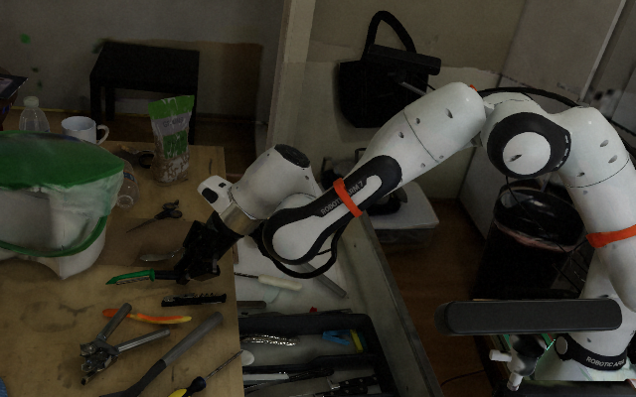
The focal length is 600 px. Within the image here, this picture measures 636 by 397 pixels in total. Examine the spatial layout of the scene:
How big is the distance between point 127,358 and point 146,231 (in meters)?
0.360

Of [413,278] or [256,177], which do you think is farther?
[413,278]

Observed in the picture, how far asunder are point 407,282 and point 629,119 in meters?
1.140

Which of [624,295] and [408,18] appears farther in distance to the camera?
[408,18]

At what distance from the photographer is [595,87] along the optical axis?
7.837 feet

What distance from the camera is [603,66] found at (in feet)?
7.706

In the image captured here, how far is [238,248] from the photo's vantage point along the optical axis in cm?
163.8

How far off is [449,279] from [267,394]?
5.810 ft

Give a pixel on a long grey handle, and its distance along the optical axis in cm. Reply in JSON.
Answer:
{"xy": [210, 325], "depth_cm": 109.3}

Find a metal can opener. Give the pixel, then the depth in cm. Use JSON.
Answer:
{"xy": [103, 352], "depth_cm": 97.9}

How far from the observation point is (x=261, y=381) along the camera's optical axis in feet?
4.092

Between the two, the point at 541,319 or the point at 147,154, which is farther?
the point at 147,154

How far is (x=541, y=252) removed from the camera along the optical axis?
90.82 inches

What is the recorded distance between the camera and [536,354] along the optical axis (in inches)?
21.72

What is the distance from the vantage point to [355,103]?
9.347 feet

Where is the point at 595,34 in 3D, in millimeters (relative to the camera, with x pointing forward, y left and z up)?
(2365, -1094, 648)

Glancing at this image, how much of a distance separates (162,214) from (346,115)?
1684 mm

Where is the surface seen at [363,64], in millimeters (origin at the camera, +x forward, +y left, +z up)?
(2765, -208, 620)

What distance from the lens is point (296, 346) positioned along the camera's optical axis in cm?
135.8
